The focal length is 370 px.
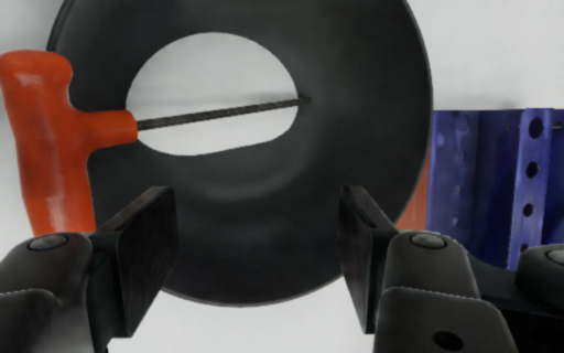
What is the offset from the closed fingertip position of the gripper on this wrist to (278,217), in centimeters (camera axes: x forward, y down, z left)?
(11.3, 1.3, -0.5)

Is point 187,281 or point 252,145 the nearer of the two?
point 187,281

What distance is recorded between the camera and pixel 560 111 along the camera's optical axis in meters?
0.233

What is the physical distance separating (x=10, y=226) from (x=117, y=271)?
0.135 metres

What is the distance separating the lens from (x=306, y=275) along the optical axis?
0.622ft

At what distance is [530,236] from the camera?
200mm

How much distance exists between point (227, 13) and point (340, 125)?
91 mm

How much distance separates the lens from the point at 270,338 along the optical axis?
9.68 inches

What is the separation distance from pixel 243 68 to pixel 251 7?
3.2cm

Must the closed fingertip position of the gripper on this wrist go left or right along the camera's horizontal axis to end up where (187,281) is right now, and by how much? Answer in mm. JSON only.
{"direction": "left", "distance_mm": 37}

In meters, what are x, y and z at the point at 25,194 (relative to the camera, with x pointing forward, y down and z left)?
(0.115, 0.006, 0.081)

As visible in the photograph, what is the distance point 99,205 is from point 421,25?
0.750 feet

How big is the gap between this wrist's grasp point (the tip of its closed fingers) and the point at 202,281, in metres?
0.083

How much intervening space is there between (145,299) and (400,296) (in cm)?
6.3

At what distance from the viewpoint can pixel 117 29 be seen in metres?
0.162

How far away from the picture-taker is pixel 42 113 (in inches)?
4.38

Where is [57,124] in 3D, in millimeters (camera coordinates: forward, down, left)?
(115, -16, 70)

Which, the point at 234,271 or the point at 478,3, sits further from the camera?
the point at 478,3

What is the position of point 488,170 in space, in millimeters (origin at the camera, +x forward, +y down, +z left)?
(233, -4, -132)

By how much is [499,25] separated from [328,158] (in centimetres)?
17.6

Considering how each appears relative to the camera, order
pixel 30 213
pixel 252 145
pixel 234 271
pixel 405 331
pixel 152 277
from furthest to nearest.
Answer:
pixel 252 145 > pixel 234 271 > pixel 30 213 > pixel 152 277 > pixel 405 331

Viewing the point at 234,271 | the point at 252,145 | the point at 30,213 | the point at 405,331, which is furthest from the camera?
the point at 252,145

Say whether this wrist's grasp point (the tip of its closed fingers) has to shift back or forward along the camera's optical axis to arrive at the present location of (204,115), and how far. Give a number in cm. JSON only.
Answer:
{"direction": "forward", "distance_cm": 5.5}

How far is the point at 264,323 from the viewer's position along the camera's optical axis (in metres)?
0.243

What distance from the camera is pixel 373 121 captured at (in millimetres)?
214

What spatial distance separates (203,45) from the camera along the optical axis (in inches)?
7.73

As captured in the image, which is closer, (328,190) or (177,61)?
(177,61)
